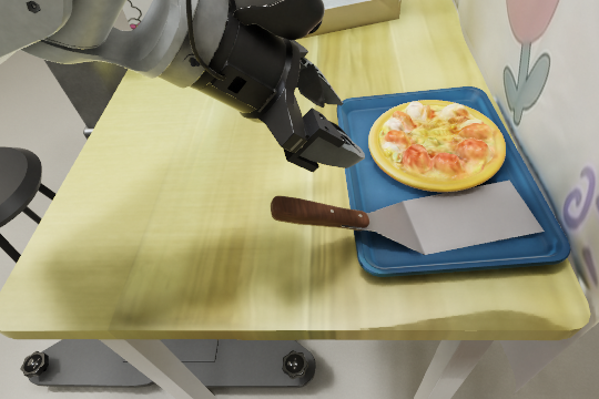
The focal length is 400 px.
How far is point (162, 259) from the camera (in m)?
0.464
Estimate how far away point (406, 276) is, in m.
0.420
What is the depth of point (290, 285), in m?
0.427
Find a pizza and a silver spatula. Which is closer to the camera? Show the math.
Pizza: pixel (458, 135), depth ≈ 51.7 cm
Silver spatula: pixel (400, 224), depth ≈ 45.0 cm
Compare the depths: 45.0 < 51.7
Answer: silver spatula
